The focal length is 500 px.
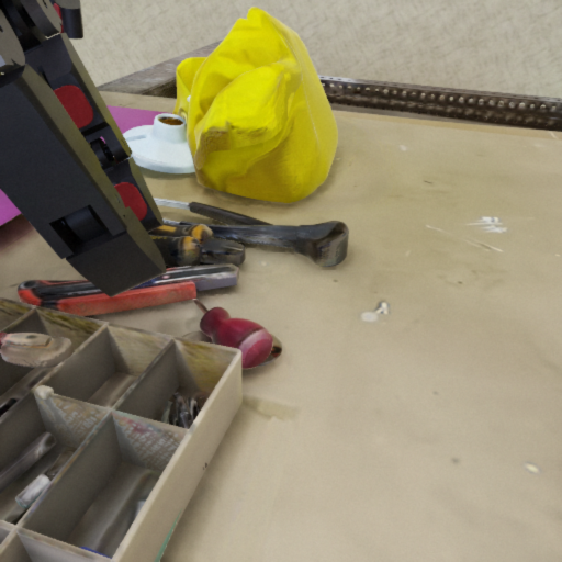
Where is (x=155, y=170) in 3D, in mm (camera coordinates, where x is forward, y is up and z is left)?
(560, 123, 140)

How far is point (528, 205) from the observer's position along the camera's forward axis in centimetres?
52.9

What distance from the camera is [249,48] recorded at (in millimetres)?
471

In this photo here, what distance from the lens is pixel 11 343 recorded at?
25.6cm

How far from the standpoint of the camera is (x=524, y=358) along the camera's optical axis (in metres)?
0.333

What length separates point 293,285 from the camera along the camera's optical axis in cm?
39.7

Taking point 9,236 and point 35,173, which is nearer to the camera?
point 35,173

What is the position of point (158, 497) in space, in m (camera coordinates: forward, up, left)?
(0.196, -0.085, 0.048)

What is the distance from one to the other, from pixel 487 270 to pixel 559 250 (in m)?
0.084

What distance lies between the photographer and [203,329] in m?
0.331

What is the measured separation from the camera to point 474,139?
2.313ft

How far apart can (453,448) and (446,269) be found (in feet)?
0.610

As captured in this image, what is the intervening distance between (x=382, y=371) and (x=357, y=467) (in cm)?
7.5

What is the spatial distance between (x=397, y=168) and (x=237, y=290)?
315mm

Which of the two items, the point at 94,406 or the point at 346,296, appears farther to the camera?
the point at 346,296

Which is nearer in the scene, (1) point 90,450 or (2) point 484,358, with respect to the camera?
(1) point 90,450

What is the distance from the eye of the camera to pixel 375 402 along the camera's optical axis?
0.298 metres
